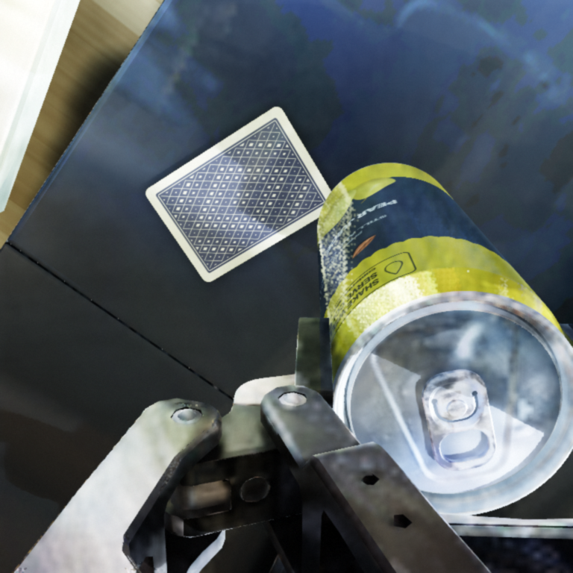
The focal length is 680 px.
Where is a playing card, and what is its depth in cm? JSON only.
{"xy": [254, 173], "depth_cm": 36.7}
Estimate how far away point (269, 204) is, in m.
0.372
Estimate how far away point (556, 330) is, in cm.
13.6
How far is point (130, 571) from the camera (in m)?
0.083
